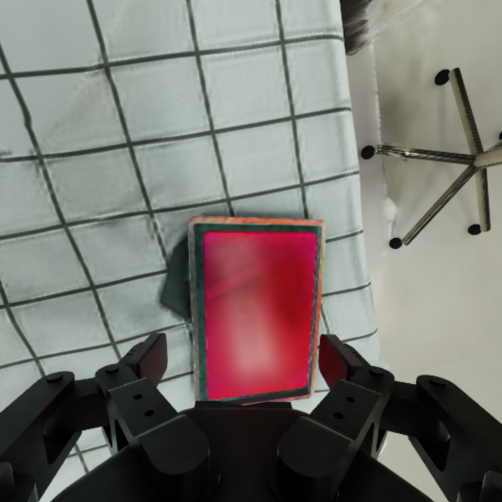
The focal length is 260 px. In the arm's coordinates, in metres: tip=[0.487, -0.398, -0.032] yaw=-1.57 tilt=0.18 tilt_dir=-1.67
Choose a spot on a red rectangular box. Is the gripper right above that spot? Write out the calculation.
Red rectangular box: at (255, 293)
Going straight down, the gripper lands at: (238, 334)
Error right in the picture ≈ 0.011 m
Error up in the picture ≈ 0.026 m
Picture right, in the arm's axes = (cos(yaw), sin(yaw)) = (cos(-1.57), sin(-1.57)) = (0.001, -1.000)
Picture up, in the arm's axes = (-sin(yaw), cos(yaw)) = (1.000, 0.001)
Move = error right · picture right + error up · picture up = 0.011 · (0.001, -1.000) + 0.026 · (1.000, 0.001) = (0.026, -0.011) m
Goal = tip + move = (0.487, -0.398) + (0.026, -0.011) = (0.513, -0.409) m
Length of the move = √(0.026² + (-0.011)²) = 0.028 m
Lined up (within 0.02 m)? 0.028 ≥ 0.02, so no
